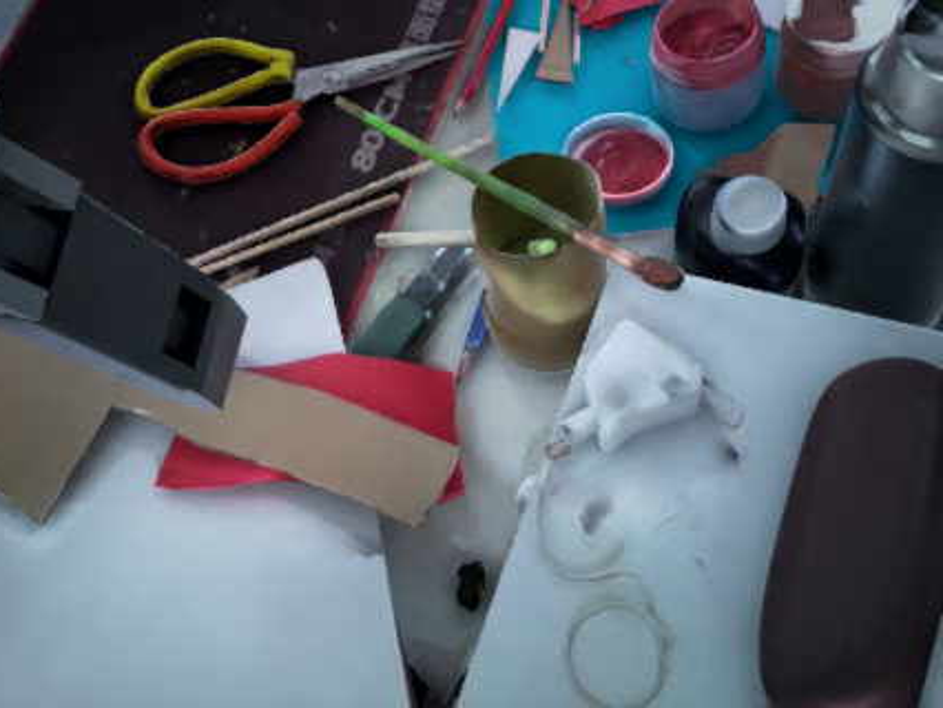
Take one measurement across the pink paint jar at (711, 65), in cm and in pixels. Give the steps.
Physical size ≈ 6.0 cm
Endpoints: (650, 65), (763, 65)
Apparent size = 763 - 650 = 113 px
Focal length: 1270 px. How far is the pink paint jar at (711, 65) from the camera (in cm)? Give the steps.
Depth = focal length · physical size / apparent size = 1270 · 6.0 / 113 = 67.4 cm
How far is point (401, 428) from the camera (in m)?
0.619
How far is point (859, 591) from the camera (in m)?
0.470
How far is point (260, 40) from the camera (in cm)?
80.3
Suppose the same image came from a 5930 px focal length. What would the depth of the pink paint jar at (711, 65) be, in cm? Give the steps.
Depth = focal length · physical size / apparent size = 5930 · 6.0 / 113 = 314.9 cm
